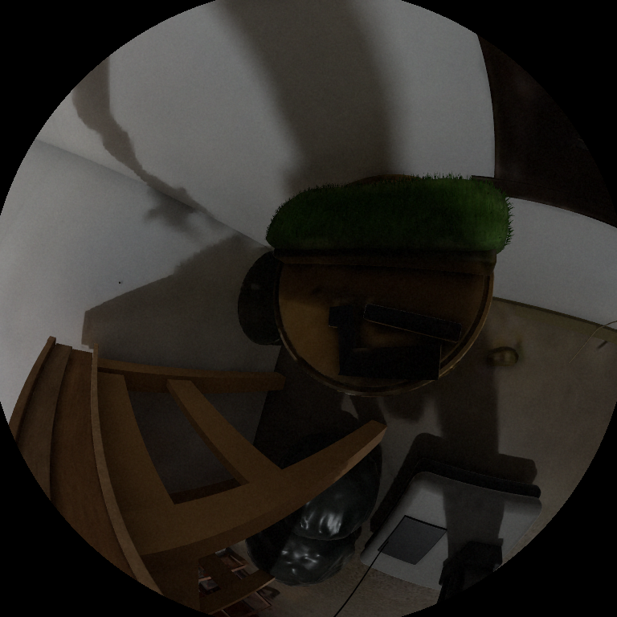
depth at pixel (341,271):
0.27 m.
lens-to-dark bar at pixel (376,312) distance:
0.21 m.
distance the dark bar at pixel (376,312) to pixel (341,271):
0.08 m.
